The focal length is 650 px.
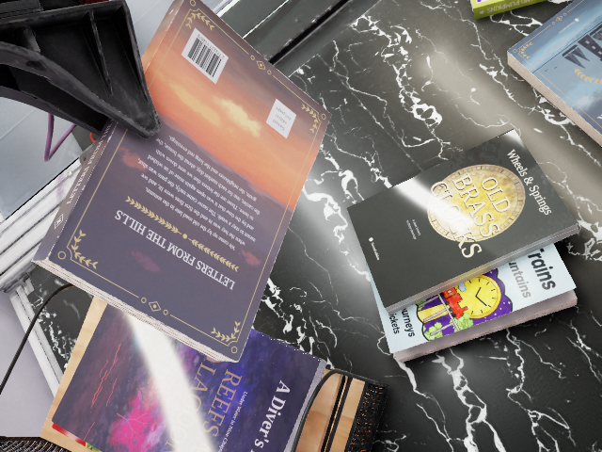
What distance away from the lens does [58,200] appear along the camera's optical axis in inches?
37.99

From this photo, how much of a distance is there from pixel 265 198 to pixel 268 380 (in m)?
0.167

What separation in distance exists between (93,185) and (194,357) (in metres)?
0.238

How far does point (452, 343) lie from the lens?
0.701m

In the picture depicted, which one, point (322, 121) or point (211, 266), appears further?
point (322, 121)

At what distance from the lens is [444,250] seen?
0.705 m

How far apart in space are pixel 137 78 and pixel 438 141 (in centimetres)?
48.2

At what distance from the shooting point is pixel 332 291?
78.2cm

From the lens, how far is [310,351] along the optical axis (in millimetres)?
767

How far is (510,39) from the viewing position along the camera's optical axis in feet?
2.652

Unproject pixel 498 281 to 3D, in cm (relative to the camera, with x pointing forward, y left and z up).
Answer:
(68.2, -20.7, -5.8)

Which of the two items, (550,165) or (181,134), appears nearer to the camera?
(181,134)

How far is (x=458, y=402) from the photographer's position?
0.696 metres

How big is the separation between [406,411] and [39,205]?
0.618 metres

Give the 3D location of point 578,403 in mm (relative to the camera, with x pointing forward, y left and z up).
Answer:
(658, -282, -180)

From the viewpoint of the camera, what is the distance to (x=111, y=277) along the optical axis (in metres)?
0.380

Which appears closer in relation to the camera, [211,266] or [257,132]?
[211,266]
